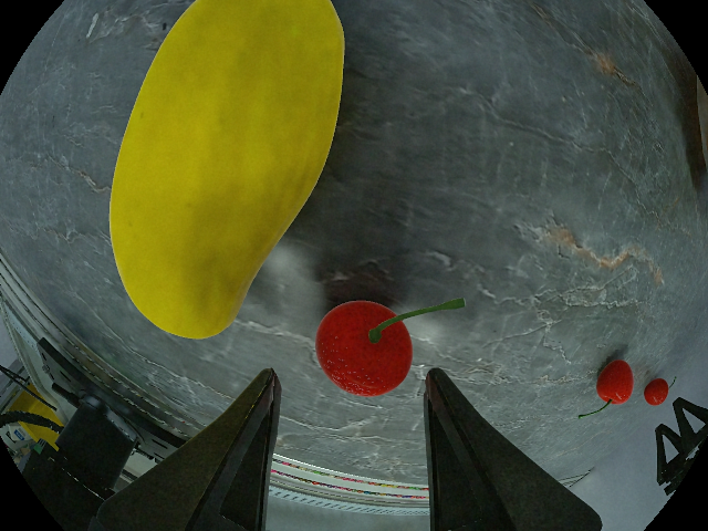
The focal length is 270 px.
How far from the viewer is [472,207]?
0.329 feet

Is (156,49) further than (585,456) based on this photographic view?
No

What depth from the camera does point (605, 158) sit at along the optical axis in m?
0.087

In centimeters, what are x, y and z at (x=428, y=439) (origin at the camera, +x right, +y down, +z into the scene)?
(2.7, 6.4, 8.2)

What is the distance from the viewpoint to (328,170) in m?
0.095

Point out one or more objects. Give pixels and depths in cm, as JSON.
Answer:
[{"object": "yellow long fruit", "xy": [214, 183], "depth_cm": 4.7}, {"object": "red small fruit", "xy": [620, 392], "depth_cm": 12.0}]

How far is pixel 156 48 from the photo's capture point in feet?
0.223

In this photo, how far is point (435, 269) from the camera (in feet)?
0.366

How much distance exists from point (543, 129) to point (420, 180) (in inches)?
2.45

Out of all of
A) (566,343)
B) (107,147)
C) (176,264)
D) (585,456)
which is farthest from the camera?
(585,456)

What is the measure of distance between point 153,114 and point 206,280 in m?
0.042

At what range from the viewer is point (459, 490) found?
6.5 centimetres

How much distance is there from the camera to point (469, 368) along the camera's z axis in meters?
0.137

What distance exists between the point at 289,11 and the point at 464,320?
13.4 cm

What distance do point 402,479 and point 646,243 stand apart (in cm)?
28.7

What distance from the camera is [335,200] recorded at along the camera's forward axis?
10.0 cm

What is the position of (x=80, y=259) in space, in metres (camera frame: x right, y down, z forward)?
(-0.174, -0.004, 0.109)

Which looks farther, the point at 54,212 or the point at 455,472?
the point at 54,212
